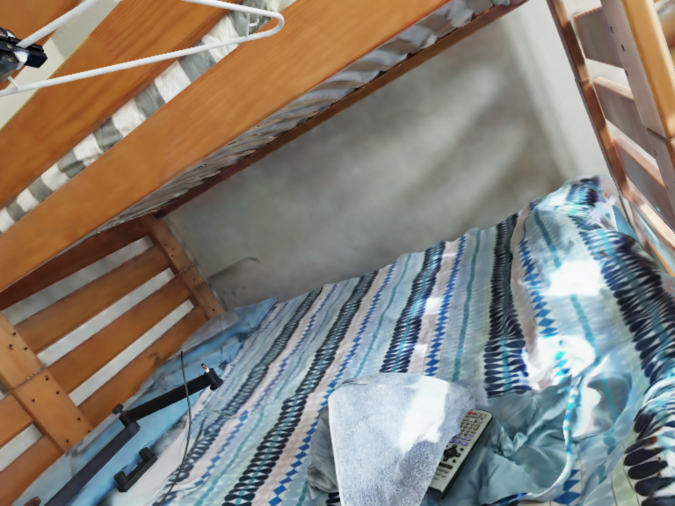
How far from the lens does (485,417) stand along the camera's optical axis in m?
0.798

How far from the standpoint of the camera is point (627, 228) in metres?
1.354

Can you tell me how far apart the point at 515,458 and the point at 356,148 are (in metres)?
1.575

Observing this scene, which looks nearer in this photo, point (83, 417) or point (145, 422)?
point (145, 422)

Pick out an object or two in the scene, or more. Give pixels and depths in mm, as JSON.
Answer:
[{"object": "teal cloth", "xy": [530, 462], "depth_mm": 653}, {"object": "grey cloth", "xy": [385, 419], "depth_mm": 772}, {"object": "remote control", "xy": [446, 475], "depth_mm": 708}]

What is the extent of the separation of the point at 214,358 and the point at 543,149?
160.1cm

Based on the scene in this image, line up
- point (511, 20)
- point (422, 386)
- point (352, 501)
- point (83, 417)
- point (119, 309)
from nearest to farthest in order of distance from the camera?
1. point (352, 501)
2. point (422, 386)
3. point (511, 20)
4. point (83, 417)
5. point (119, 309)

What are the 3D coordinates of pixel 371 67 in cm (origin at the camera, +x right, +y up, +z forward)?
(11.0, 60.2, 140.7)

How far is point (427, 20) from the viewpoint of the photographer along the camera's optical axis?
3.855 feet

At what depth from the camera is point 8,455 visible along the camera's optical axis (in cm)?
161.0

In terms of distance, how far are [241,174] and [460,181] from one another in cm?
112.3

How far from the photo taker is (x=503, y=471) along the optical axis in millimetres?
683

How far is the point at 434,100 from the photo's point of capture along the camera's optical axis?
1820 mm

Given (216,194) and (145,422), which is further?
(216,194)

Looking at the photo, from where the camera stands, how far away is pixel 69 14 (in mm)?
479

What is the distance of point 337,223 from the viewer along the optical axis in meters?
2.223

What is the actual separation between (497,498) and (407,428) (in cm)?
18.1

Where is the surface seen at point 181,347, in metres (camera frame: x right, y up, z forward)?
(-0.745, -0.451, 2.077)
